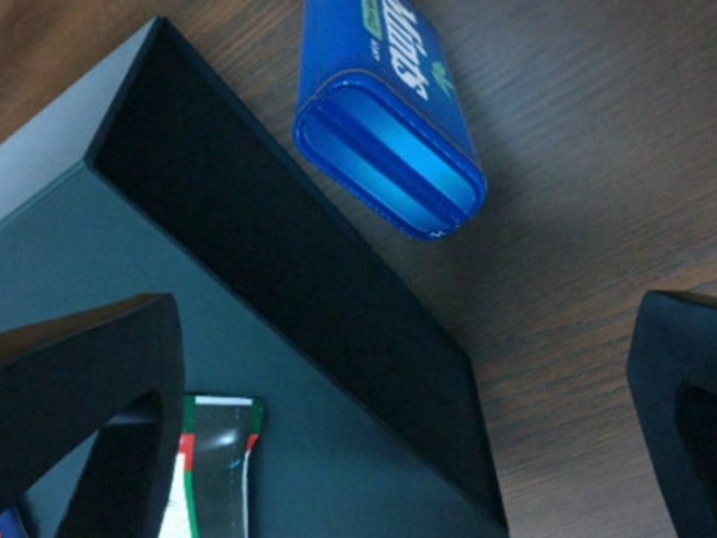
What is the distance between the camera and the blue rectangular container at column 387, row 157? About 5.2 in
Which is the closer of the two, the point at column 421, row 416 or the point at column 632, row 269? The point at column 421, row 416
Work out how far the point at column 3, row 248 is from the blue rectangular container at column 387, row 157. About 3.3 in
